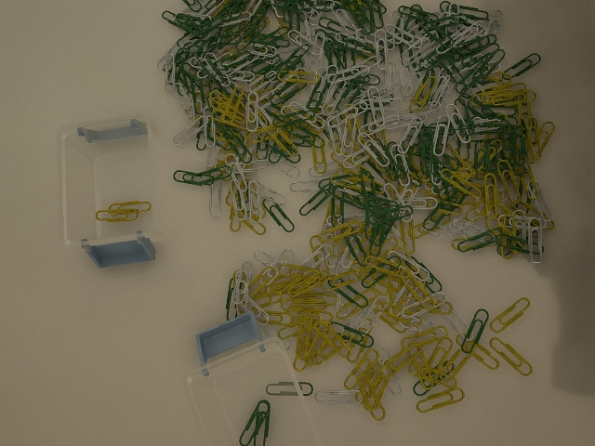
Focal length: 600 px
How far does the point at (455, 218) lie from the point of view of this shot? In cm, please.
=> 37.7 cm
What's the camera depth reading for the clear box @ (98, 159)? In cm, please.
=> 41.3 cm
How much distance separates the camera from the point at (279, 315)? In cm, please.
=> 37.4 cm
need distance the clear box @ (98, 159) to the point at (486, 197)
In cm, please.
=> 25.9 cm
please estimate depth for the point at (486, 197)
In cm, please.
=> 37.3 cm
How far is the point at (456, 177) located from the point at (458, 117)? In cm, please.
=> 4.0 cm
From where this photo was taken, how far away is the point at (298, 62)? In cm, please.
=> 41.2 cm
